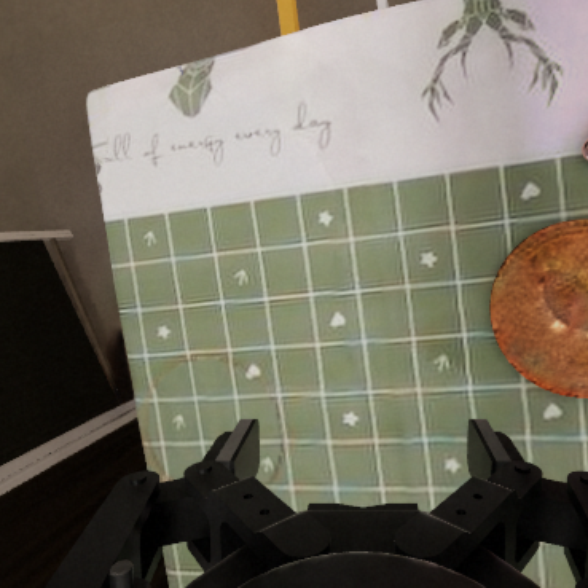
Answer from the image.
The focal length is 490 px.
Question: The brown round coaster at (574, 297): how far in front of the fingers, along the direction the hand points, in millimeters? Use a full sentence.
Answer: The approach-axis offset between the TCP and the brown round coaster is 220 mm.

Question: The gripper should point straight at the brown round coaster. How far must it move in each in-plane direction, in millimeters? Use a full sentence.
Answer: Before approaching the brown round coaster, the arm must first move 180 mm to the right and 21 mm up.

